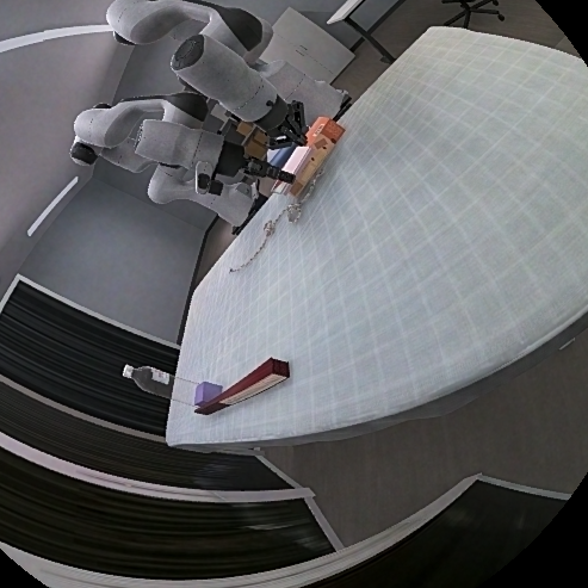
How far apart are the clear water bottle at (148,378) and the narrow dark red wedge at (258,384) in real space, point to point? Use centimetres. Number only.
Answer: 32.0
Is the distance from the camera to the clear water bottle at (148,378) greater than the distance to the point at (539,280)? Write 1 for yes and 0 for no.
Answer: 1
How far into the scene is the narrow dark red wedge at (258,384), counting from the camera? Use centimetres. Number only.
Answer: 43.3
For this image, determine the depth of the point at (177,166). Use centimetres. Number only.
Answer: 48.1
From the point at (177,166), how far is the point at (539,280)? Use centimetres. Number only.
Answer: 63.0
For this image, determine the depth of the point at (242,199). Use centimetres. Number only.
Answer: 91.5
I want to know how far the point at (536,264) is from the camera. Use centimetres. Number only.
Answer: 17.7
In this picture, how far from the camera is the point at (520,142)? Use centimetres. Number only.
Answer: 20.0
